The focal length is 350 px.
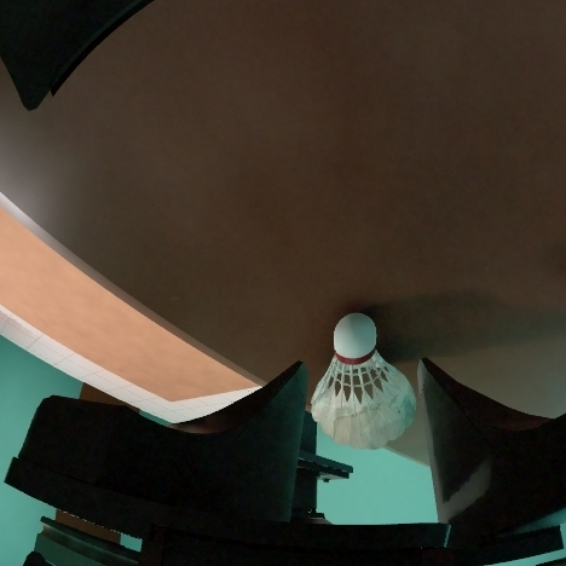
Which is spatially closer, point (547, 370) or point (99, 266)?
point (99, 266)

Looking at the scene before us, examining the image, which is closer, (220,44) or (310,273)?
(220,44)

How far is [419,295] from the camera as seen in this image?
0.538 feet

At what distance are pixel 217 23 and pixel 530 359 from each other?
0.269 metres

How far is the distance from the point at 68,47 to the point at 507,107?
0.380 ft

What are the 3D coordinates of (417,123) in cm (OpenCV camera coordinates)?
(4.0, -5.1, 9.7)

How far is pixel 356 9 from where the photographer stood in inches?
2.88

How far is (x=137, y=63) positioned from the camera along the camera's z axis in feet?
0.299

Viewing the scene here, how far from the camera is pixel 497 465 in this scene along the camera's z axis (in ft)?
0.166

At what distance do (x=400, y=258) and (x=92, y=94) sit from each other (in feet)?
0.457

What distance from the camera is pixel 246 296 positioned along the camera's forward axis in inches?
7.13

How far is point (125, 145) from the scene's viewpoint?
0.116 meters

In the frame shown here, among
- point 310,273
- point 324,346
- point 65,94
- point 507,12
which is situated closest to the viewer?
point 507,12

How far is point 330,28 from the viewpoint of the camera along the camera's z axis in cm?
7.9

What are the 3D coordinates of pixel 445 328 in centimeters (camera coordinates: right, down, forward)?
(9.3, 2.5, 18.4)

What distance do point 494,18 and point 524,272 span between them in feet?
0.390

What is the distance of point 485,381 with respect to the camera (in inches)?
9.37
